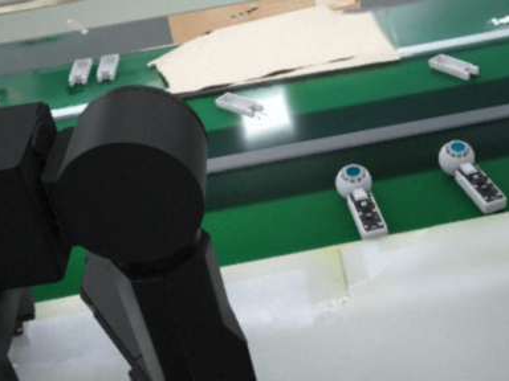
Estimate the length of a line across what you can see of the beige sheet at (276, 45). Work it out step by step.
True size ≈ 62.6 cm
Edge pixels: (148, 67), (389, 27)
Size in pixels = √((389 - 148)² + (67 - 27)²) = 244 px
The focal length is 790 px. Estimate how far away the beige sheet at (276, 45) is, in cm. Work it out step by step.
Distance from the camera = focal length × true size / size in pixels = 790 × 62.6 / 244 = 202.7 cm
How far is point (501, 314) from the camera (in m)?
1.171
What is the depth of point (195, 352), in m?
0.742
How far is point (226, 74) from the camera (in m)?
1.926
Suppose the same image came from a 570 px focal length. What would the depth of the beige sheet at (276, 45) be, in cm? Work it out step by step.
Distance from the camera = focal length × true size / size in pixels = 570 × 62.6 / 244 = 146.2 cm
